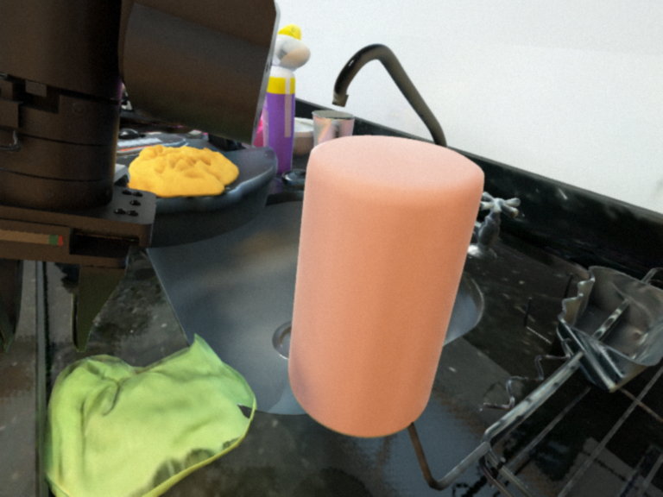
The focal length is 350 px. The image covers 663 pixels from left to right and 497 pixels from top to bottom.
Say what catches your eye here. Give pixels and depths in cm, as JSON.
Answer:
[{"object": "pink cylinder", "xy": [360, 242], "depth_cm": 11.6}, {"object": "yellow cloth", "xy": [184, 181], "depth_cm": 40.3}, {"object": "metal tap spout", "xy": [351, 72], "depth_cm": 37.3}, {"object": "green cloth", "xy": [118, 437], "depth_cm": 23.3}, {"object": "wire dish rack", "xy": [542, 395], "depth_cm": 24.6}]

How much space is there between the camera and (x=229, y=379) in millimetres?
295

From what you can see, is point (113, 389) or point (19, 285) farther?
point (113, 389)

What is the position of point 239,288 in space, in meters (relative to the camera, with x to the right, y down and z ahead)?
(-0.159, 0.069, 0.612)

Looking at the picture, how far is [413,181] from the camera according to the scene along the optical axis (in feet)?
0.35

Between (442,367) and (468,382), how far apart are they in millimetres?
24

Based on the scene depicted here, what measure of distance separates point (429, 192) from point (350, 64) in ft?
1.04

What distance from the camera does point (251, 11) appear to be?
0.15 m

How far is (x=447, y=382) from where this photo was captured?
0.30 meters

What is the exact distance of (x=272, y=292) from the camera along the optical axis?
0.61 meters

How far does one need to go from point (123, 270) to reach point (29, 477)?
132 millimetres

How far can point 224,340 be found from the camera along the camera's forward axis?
511 mm

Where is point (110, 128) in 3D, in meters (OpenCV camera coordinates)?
(-0.113, -0.061, 0.181)

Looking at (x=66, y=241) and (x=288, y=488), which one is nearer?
(x=66, y=241)

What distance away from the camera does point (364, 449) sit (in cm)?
24.7

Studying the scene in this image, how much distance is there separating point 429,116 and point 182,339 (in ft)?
1.25

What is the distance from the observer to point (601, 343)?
0.25 meters

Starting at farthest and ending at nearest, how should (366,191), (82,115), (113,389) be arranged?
(113,389) → (82,115) → (366,191)
